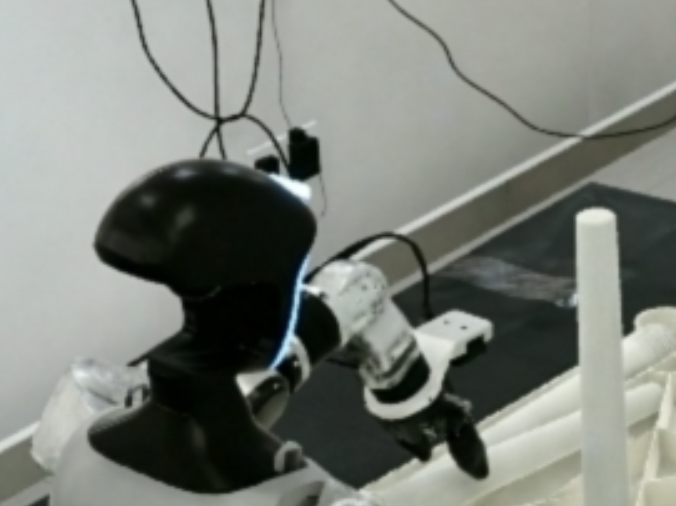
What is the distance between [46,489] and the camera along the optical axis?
160.87 inches

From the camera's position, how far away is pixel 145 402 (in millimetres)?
1762

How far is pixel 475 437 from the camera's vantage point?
2.219 m

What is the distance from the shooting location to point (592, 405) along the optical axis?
1.898 m

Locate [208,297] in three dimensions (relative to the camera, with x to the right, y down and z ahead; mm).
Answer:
(-88, 30, 1796)

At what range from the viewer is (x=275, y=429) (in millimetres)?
2526

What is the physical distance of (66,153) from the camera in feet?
13.216

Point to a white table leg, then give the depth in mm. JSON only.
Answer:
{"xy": [597, 454], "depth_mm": 1912}

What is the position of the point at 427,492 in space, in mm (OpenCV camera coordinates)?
(76, 204, 2246)

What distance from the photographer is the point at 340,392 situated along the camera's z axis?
2587 mm

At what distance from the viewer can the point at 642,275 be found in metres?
2.780
